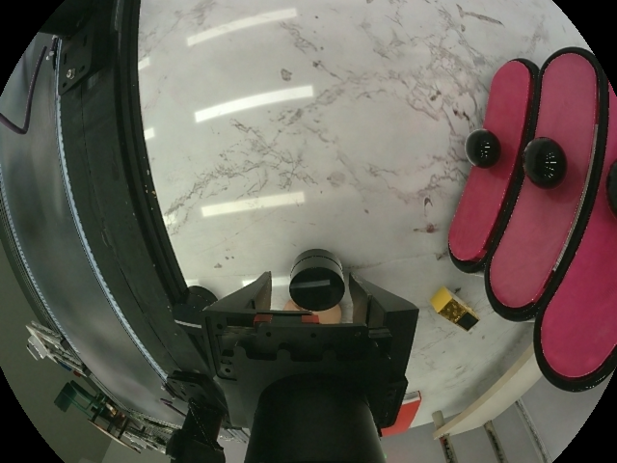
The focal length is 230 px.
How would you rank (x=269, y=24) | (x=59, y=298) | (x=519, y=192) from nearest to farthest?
(x=519, y=192)
(x=269, y=24)
(x=59, y=298)

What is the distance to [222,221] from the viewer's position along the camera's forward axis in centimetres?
19.6

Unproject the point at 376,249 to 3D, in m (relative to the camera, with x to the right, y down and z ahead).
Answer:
(0.061, 0.016, 0.203)

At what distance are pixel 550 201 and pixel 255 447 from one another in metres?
0.189

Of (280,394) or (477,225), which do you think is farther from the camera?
(477,225)

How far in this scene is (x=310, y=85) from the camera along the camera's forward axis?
153 millimetres

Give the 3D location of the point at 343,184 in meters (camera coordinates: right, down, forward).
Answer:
(0.028, -0.038, 0.182)

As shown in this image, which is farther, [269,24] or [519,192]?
[269,24]

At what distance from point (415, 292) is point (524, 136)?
0.201 meters

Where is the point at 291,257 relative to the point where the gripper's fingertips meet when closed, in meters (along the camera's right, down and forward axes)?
(-0.018, -0.023, 0.017)

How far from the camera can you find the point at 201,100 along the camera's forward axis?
15.6 cm

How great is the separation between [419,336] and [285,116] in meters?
0.284

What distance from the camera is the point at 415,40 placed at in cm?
13.2

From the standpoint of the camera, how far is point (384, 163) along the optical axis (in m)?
0.174

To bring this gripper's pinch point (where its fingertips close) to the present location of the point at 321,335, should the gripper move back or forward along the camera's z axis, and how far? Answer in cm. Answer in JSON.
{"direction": "back", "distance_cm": 9.6}

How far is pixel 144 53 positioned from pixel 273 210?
0.674 ft

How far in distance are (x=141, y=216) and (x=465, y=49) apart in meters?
0.359

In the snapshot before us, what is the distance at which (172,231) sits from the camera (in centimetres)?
20.1

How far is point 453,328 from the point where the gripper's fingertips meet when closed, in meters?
0.212

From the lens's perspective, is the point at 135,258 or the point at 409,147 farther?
the point at 135,258

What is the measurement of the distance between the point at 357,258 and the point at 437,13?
245 mm

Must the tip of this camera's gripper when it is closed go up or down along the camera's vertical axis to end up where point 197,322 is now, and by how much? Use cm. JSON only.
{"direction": "down", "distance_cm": 4.6}

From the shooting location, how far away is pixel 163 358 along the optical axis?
0.281m

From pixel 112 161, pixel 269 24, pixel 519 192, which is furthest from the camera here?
pixel 112 161

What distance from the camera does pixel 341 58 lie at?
14.3 cm

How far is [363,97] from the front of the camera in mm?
155

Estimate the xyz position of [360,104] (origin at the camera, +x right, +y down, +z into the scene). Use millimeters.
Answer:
(40, -98, 157)
